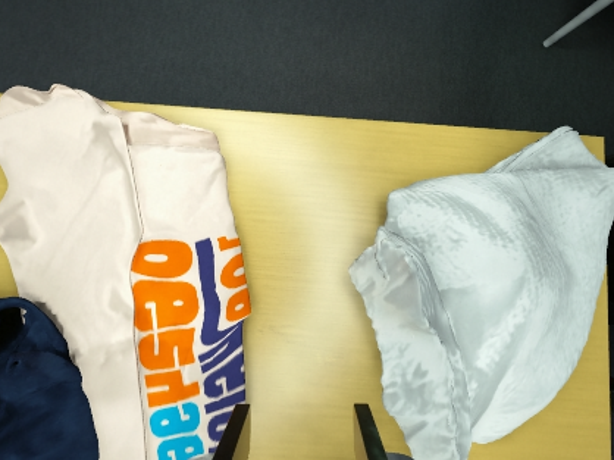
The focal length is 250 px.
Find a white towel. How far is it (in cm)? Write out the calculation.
Position in the image: (476, 297)
Endpoints: (464, 173), (550, 400)
Span in the image = sqrt((550 - 464)^2 + (400 - 173)^2) = 243 px
Real span: about 19.6 cm
Depth = focal length * real span / span in the image = 250 * 19.6 / 243 = 20.2 cm
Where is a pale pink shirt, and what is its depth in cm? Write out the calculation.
Position in the image: (149, 353)
Endpoints: (17, 288), (240, 246)
Span in the image = sqrt((240 - 17)^2 + (288 - 246)^2) = 227 px
Real span: about 19.9 cm
Depth = focal length * real span / span in the image = 250 * 19.9 / 227 = 21.9 cm
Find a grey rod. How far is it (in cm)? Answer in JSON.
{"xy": [589, 12], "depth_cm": 90.1}
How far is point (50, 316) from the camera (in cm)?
22.3
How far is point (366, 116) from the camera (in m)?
1.017
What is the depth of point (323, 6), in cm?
105.2
